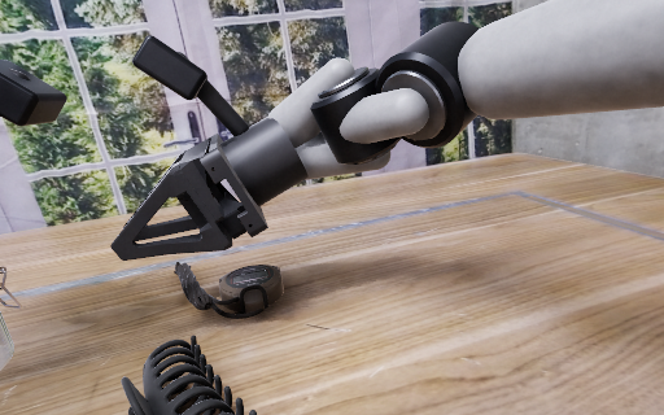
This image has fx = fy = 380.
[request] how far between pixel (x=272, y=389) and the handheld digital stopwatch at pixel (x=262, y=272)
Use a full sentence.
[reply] The actual distance between pixel (x=272, y=389) and the handheld digital stopwatch at pixel (x=262, y=272) is close to 0.133 m.
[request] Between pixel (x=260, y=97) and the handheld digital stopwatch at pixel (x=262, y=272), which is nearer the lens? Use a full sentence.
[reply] Depth-wise, of the handheld digital stopwatch at pixel (x=262, y=272) and pixel (x=260, y=97), the nearer is the handheld digital stopwatch at pixel (x=262, y=272).
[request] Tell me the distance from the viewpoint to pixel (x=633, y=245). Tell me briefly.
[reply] The image puts pixel (x=633, y=245) at a depth of 0.391 m.
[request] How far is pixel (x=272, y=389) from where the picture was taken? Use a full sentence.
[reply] Seen from the camera, pixel (x=272, y=389) lies at a depth of 0.245 m.
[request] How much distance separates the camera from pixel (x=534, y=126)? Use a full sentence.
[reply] Seen from the camera, pixel (x=534, y=126) lies at a depth of 0.836 m.
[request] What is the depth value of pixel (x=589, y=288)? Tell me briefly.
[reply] The camera sees pixel (x=589, y=288) at a depth of 0.324 m.
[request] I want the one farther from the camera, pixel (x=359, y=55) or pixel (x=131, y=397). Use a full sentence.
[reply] In terms of distance to the camera, between pixel (x=359, y=55) and pixel (x=131, y=397) the larger belongs to pixel (x=359, y=55).
